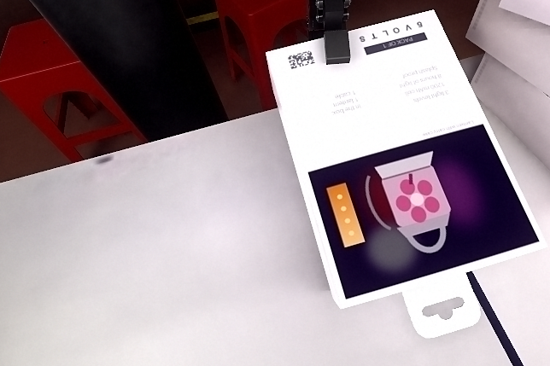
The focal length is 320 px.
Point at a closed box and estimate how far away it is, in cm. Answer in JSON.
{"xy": [434, 217], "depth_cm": 17.7}
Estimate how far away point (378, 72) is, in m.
0.204
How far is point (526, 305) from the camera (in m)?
0.212
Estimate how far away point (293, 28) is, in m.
1.424
